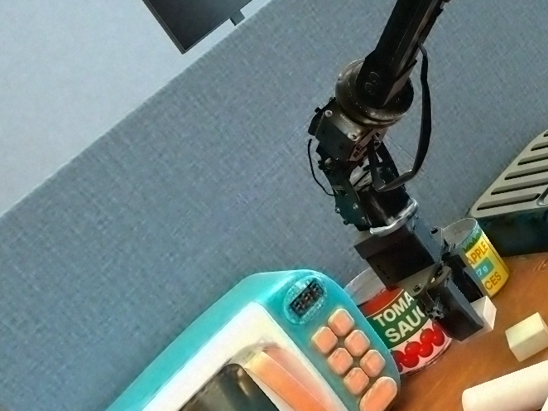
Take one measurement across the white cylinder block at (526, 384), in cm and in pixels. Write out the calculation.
True size ≈ 2.9 cm
Endpoints: (521, 369), (536, 410)
Apparent size = √((536 − 521)² + (410 − 369)²) = 44 px
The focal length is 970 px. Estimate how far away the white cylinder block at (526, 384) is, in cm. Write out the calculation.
Depth = focal length × true size / apparent size = 970 × 2.9 / 44 = 63.9 cm
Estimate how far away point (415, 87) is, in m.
0.930
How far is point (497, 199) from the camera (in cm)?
91.7
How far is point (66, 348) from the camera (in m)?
0.768
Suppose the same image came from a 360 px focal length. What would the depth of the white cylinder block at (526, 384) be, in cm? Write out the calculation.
Depth = focal length × true size / apparent size = 360 × 2.9 / 44 = 23.7 cm
